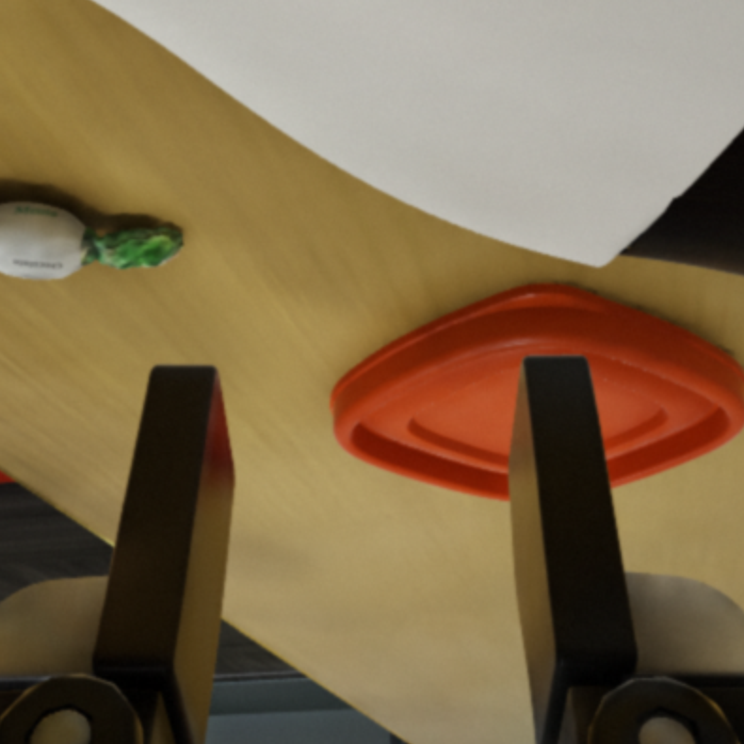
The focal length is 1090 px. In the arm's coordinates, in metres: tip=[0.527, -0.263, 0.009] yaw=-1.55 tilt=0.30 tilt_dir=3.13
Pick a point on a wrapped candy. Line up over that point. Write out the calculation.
Wrapped candy: at (55, 249)
Going straight down, the gripper lands at: (377, 14)
Offset right in the picture ≈ -0.073 m
Offset up in the picture ≈ -0.091 m
Picture right, in the arm's axes = (cos(yaw), sin(yaw)) = (cos(-1.55), sin(-1.55)) = (0.021, -1.000)
Picture up, in the arm's axes = (-sin(yaw), cos(yaw)) = (1.000, 0.021)
Move = offset right × picture right + offset up × picture up = -0.073 × (0.021, -1.000) + (-0.091) × (1.000, 0.021) = (-0.093, 0.071) m
Target = tip + move = (0.527, -0.263) + (-0.093, 0.071) = (0.434, -0.192) m
Distance to move = √((-0.093)² + 0.071²) = 0.117 m
Lined up already (within 0.02 m)? 0.117 ≥ 0.02, so no
